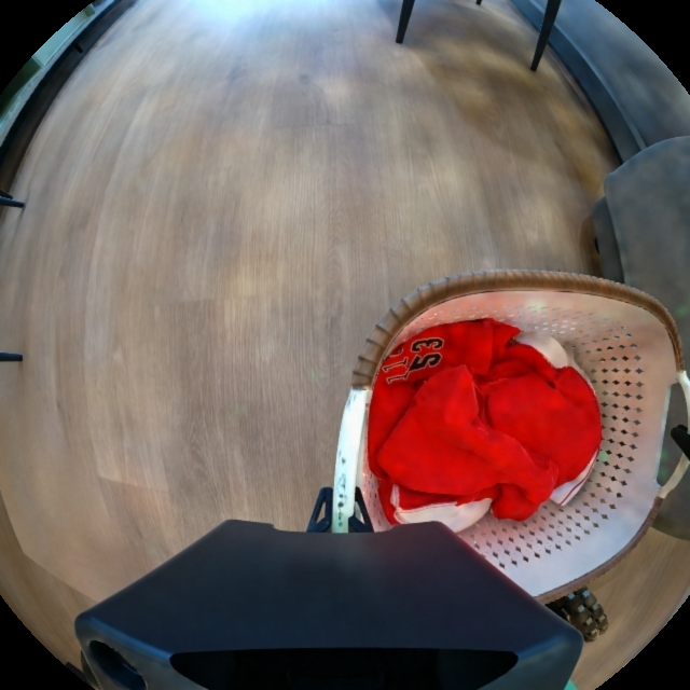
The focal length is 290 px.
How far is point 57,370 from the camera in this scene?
0.388 meters

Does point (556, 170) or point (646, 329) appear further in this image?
point (556, 170)

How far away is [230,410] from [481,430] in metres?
0.330

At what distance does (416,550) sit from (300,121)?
57.2cm

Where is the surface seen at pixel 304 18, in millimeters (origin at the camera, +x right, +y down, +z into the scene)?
(-109, -877, 429)

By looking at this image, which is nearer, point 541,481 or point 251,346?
point 541,481

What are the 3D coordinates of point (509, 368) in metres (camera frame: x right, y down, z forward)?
(0.154, 0.022, 0.245)

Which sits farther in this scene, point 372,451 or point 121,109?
point 121,109

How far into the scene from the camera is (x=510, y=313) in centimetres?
20.4

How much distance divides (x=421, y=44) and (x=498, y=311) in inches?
29.08

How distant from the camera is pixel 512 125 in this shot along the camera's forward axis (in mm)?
413

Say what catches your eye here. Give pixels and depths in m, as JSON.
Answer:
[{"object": "laundry basket", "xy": [581, 309], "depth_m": 0.173}, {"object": "red clothing", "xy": [511, 441], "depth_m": 0.195}]

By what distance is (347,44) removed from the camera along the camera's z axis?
0.422 meters

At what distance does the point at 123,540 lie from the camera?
374mm

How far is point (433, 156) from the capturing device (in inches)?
16.01

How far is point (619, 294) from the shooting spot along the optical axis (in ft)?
0.431

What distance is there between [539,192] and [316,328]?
473 mm

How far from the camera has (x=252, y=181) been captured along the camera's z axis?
0.403 metres
